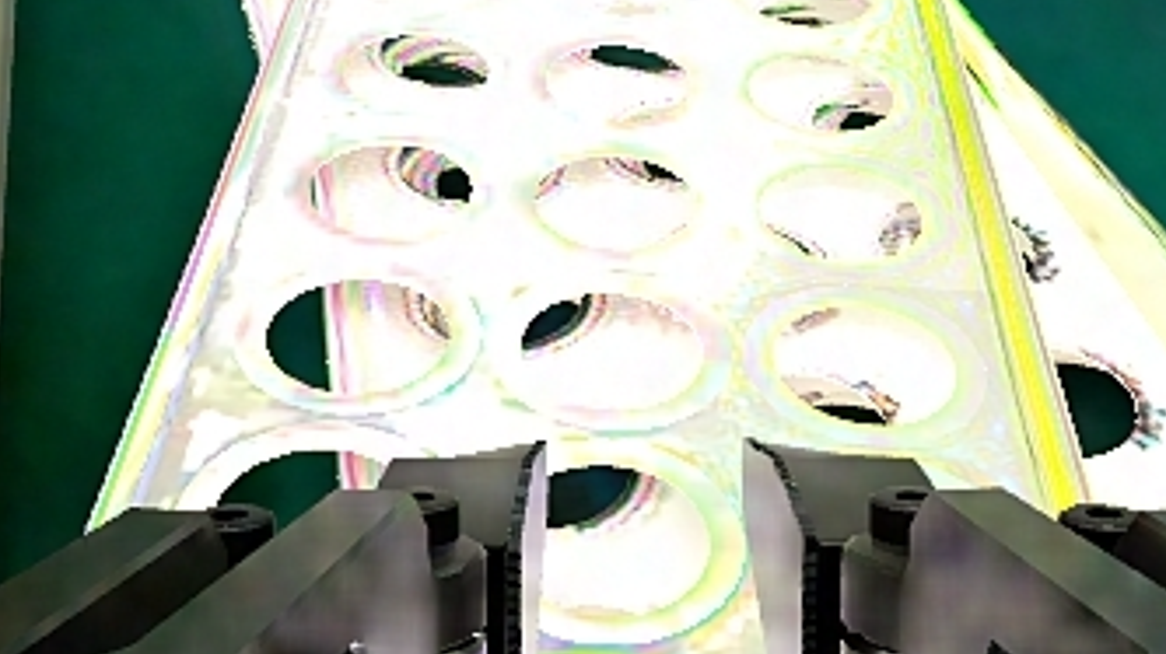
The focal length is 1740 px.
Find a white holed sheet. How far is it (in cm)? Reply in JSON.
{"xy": [183, 428], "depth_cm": 21.9}
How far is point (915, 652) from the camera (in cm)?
11.7
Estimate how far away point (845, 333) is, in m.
0.248
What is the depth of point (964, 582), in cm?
10.8
